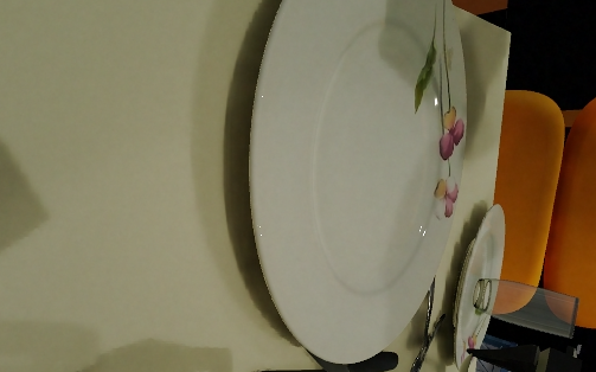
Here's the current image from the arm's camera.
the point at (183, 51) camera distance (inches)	5.1
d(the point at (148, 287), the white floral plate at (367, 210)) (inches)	5.6
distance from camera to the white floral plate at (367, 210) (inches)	8.6
